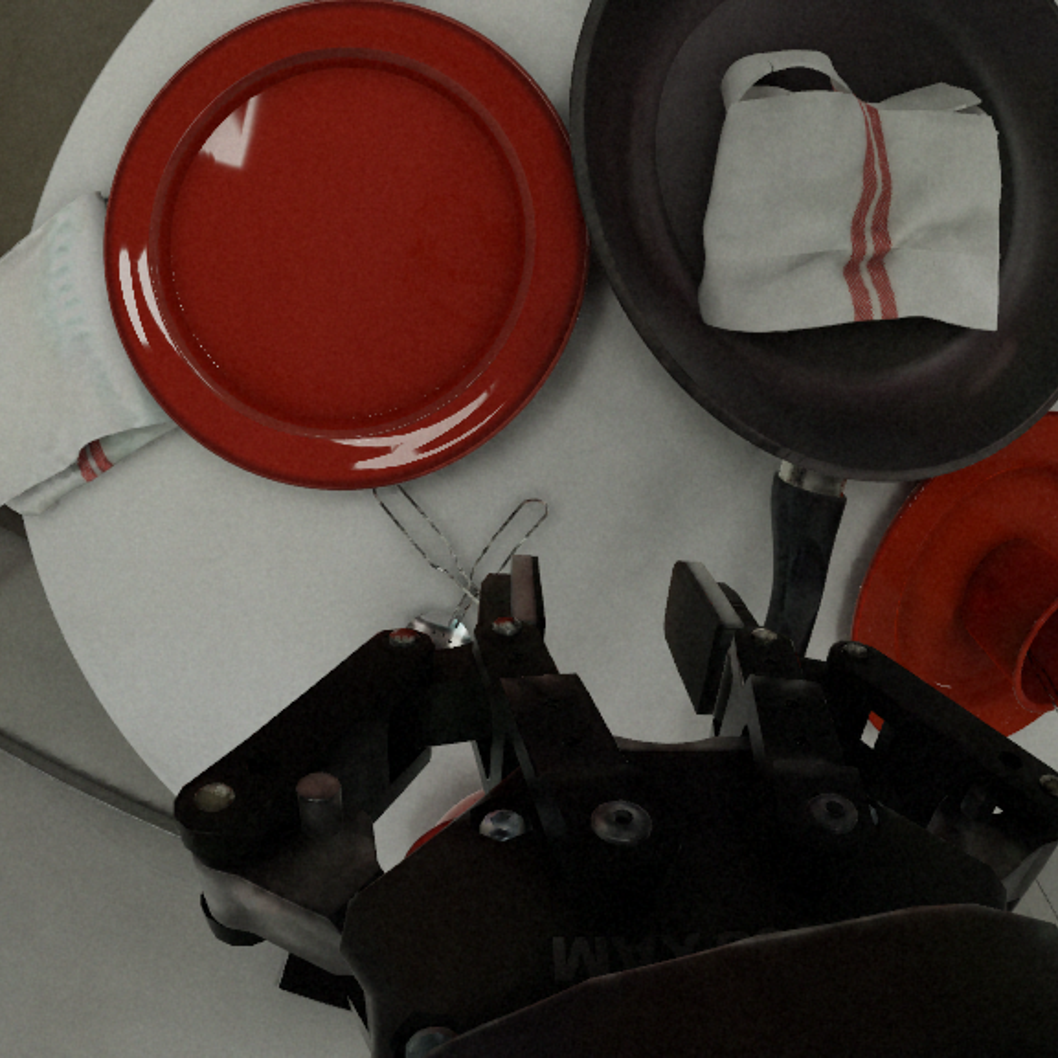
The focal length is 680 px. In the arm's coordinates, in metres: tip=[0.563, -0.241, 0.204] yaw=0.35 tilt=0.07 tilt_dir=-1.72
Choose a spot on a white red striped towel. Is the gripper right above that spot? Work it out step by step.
White red striped towel: at (776, 225)
Going straight down, the gripper lands at: (565, 407)
Gap right in the image ≈ 0.094 m
Gap up in the image ≈ 0.107 m
Image right, in the arm's axes = (cos(yaw), sin(yaw)) = (cos(0.35), sin(0.35)) = (0.939, 0.343)
Image up, in the arm's axes = (-sin(yaw), cos(yaw)) = (-0.343, 0.939)
Move = gap right × image right + gap up × image up = 0.094 × (0.939, 0.343) + 0.107 × (-0.343, 0.939) = (0.052, 0.133) m
Target = tip + move = (0.563, -0.241) + (0.052, 0.133) = (0.615, -0.108) m
Distance to move = √(0.052² + 0.133²) = 0.143 m
Lined up (within 0.02 m)? 0.143 ≥ 0.02, so no
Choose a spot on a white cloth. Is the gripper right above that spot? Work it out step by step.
White cloth: at (35, 441)
Going straight down, the gripper lands at: (565, 407)
Gap right in the image ≈ -0.320 m
Gap up in the image ≈ -0.025 m
Image right, in the arm's axes = (cos(yaw), sin(yaw)) = (cos(0.35), sin(0.35)) = (0.939, 0.343)
Image up, in the arm's axes = (-sin(yaw), cos(yaw)) = (-0.343, 0.939)
Move = gap right × image right + gap up × image up = -0.320 × (0.939, 0.343) + (-0.025) × (-0.343, 0.939) = (-0.292, -0.133) m
Target = tip + move = (0.563, -0.241) + (-0.292, -0.133) = (0.271, -0.374) m
Distance to move = √((-0.292)² + (-0.133)²) = 0.321 m
Lined up (within 0.02 m)? 0.321 ≥ 0.02, so no
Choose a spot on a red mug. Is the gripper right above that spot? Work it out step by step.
Red mug: at (1022, 618)
Going straight down, the gripper lands at: (565, 407)
Gap right in the image ≈ 0.280 m
Gap up in the image ≈ -0.077 m
Image right, in the arm's axes = (cos(yaw), sin(yaw)) = (cos(0.35), sin(0.35)) = (0.939, 0.343)
Image up, in the arm's axes = (-sin(yaw), cos(yaw)) = (-0.343, 0.939)
Move = gap right × image right + gap up × image up = 0.280 × (0.939, 0.343) + (-0.077) × (-0.343, 0.939) = (0.289, 0.024) m
Target = tip + move = (0.563, -0.241) + (0.289, 0.024) = (0.852, -0.217) m
Distance to move = √(0.289² + 0.024²) = 0.290 m
Lined up (within 0.02 m)? 0.290 ≥ 0.02, so no
